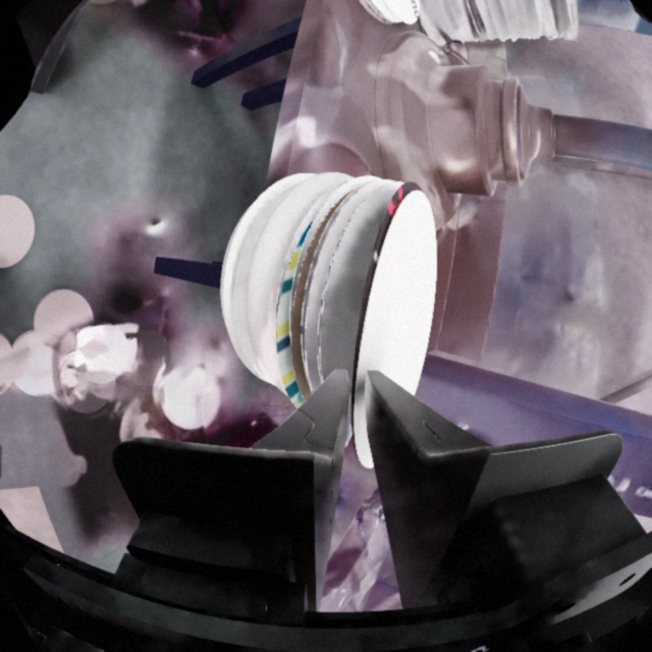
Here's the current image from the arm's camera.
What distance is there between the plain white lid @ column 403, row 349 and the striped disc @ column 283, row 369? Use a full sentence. The striped disc @ column 283, row 369 lies at a distance from the plain white lid @ column 403, row 349 of about 5.7 cm.
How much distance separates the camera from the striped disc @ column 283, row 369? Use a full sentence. The depth at the striped disc @ column 283, row 369 is 15.0 cm.
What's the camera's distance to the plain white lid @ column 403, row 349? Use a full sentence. From the lens, the plain white lid @ column 403, row 349 is about 15.7 cm away.
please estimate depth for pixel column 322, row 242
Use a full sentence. The estimated depth of pixel column 322, row 242 from the camera is 13.6 cm.
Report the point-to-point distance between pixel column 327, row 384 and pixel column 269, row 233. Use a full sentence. Going straight from pixel column 327, row 384 to pixel column 269, row 233 covers 8.2 cm.
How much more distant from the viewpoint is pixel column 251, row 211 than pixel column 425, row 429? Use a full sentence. Relative to the camera, pixel column 251, row 211 is deeper than pixel column 425, row 429 by 9.4 cm.
